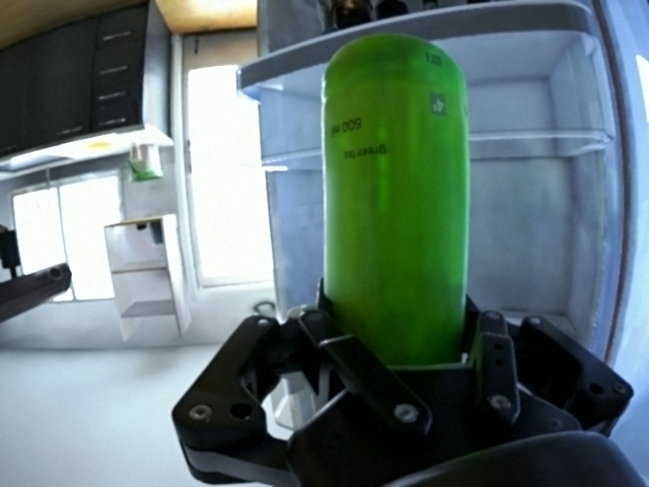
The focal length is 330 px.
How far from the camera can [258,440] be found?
70 mm

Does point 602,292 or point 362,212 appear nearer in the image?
point 362,212

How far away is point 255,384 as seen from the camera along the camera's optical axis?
9.8cm

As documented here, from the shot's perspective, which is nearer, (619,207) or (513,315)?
(619,207)

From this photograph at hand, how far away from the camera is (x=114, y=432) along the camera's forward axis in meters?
1.278

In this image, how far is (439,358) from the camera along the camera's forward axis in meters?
0.115

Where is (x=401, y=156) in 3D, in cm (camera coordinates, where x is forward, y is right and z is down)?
(11.0, 2.7, -3.0)

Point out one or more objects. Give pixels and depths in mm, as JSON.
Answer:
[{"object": "green bottle", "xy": [414, 282], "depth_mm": 113}]

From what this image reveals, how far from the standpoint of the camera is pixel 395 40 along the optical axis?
0.107 m

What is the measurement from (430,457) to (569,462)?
0.037 meters

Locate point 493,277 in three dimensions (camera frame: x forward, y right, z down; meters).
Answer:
(0.378, 0.213, 0.043)

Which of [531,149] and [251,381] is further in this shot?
[531,149]

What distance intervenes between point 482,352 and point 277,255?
1.094 ft

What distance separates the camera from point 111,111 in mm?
1493

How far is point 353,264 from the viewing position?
12.3 cm

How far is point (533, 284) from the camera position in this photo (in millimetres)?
349

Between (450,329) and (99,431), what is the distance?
1939 mm

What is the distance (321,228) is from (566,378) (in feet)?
1.284
